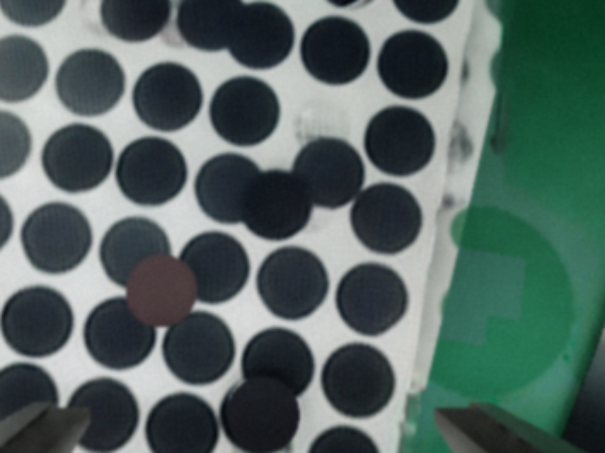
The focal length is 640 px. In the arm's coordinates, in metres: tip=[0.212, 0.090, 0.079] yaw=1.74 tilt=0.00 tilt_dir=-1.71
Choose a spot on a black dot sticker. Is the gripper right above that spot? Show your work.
Black dot sticker: pixel (276, 411)
Going straight down, the gripper lands at: (259, 430)
Gap right in the image ≈ 0.004 m
Gap up in the image ≈ 0.004 m
Image right, in the arm's axes = (cos(yaw), sin(yaw)) = (cos(1.74), sin(1.74)) = (-0.168, 0.986)
Image up, in the arm's axes = (-sin(yaw), cos(yaw)) = (-0.986, -0.168)
Move = gap right × image right + gap up × image up = 0.004 × (-0.168, 0.986) + 0.004 × (-0.986, -0.168) = (-0.005, 0.003) m
Target = tip + move = (0.212, 0.090) + (-0.005, 0.003) = (0.207, 0.093) m
Distance to move = √((-0.005)² + 0.003²) = 0.006 m
Lined up (within 0.02 m)? 0.006 < 0.02, so yes
